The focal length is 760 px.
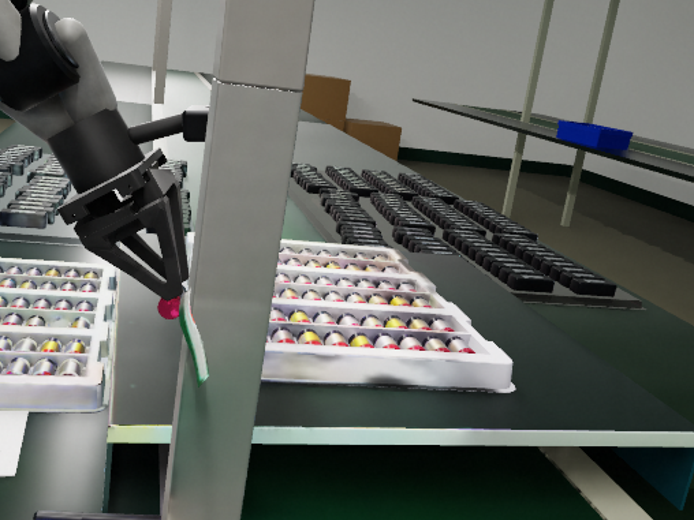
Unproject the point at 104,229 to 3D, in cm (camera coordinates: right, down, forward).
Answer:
(-17.2, -2.1, 52.7)

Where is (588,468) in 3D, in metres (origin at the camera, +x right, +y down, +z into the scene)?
(0.210, 0.183, 0.681)

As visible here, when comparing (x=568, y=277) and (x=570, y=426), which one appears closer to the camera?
(x=570, y=426)

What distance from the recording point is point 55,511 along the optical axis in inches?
19.27

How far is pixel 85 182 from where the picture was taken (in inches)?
20.87

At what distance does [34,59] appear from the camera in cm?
47.3

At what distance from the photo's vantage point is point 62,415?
62.3cm

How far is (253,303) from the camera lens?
0.416 metres

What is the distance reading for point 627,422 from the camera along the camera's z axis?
616 millimetres

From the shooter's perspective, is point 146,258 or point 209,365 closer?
point 209,365

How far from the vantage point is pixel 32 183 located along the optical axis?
4.228 ft

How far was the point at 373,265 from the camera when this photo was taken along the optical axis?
0.868 meters

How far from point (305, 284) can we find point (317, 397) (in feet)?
0.657

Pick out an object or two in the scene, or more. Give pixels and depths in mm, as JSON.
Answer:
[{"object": "white tray", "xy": [433, 370], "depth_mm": 616}, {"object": "dark green platform", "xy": [538, 412], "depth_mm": 607}]

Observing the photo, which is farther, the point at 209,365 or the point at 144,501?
the point at 144,501

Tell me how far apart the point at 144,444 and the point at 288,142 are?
0.323m

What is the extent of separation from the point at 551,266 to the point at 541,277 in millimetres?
99

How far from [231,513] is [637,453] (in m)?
0.402
